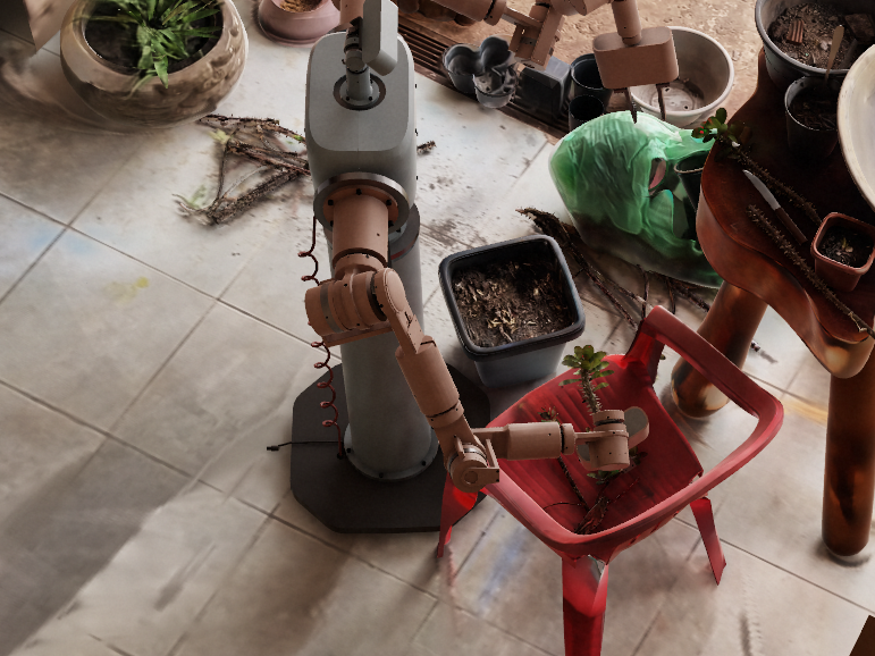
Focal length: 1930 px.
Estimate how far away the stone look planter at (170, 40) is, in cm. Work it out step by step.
Physical size ≈ 44.6 cm
Opposite edges: (65, 77), (240, 17)
Size in pixels = √((240 - 65)² + (77 - 17)²) = 185 px
Distance = focal length · physical size / size in pixels = 1930 · 44.6 / 185 = 465.3 cm
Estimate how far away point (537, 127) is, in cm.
494.7
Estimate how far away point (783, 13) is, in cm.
403.3
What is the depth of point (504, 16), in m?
3.72
